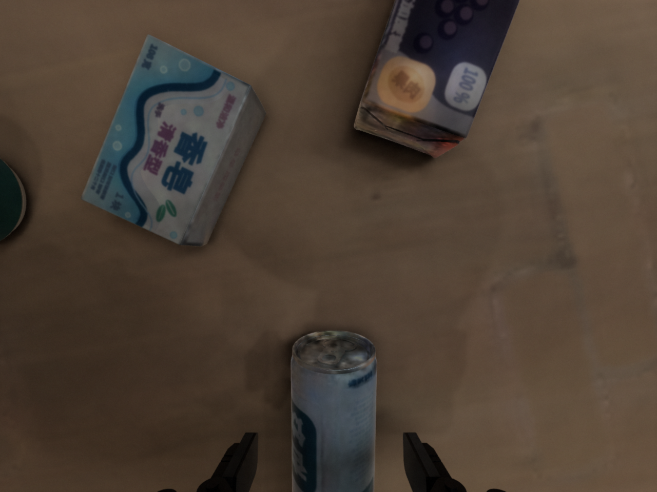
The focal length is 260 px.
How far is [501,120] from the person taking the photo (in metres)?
0.175

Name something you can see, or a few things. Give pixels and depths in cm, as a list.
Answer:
- purple juice box (443, 73): 13.3 cm

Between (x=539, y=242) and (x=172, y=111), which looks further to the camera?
(x=539, y=242)

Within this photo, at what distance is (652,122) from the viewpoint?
0.175 m

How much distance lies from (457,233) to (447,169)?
44 millimetres

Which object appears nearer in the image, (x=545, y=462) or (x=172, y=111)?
(x=172, y=111)

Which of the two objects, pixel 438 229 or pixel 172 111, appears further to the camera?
pixel 438 229

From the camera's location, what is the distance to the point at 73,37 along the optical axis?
170mm

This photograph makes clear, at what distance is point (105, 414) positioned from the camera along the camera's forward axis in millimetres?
194

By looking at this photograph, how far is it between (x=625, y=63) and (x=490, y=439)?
27.4cm

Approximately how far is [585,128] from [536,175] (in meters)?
0.043

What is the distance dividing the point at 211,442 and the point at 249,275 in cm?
13.0

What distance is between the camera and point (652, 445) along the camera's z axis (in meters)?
0.196

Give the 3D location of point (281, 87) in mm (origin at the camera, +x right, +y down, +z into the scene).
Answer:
(-31, -104, 173)

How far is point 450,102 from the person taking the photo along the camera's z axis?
5.31 inches

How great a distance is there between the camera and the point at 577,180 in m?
0.178

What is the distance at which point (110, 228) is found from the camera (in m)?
0.181

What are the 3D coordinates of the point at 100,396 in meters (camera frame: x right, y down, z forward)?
(-0.167, 0.111, 0.193)
